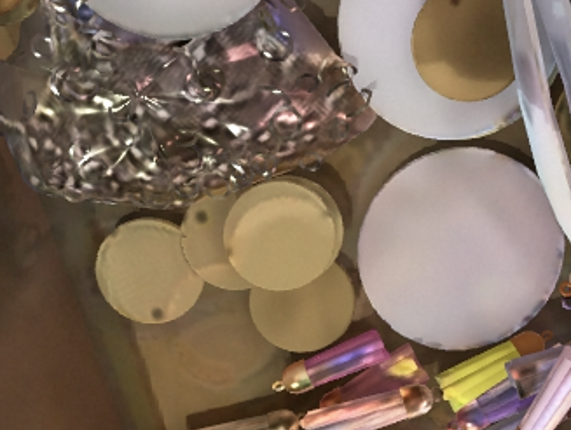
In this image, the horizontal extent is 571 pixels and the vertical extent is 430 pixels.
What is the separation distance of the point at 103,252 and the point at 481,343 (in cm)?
9.7

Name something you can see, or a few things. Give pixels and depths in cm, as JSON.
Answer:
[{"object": "silvery metal findings", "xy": [283, 105], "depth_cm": 15.8}, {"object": "round tan disc", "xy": [292, 324], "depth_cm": 17.7}]

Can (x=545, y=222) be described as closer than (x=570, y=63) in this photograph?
No

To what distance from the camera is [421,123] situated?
16.6cm

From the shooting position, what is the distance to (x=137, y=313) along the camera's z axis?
0.18 metres

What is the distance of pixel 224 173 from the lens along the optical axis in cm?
16.4

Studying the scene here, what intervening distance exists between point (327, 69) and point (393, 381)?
7.8 centimetres

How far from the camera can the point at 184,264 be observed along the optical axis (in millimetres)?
175

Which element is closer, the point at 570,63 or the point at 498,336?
the point at 570,63

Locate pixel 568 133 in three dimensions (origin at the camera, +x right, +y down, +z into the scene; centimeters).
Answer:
(6.7, -1.9, 16.6)

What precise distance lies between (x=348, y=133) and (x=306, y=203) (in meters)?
0.02

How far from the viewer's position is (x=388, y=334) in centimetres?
18.1

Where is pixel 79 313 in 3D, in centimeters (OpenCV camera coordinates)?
(-5.2, 2.5, 17.9)

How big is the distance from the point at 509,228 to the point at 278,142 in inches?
2.41

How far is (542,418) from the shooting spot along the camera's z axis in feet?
0.53

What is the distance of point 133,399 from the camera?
0.18 m

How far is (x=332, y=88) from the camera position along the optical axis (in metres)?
0.16
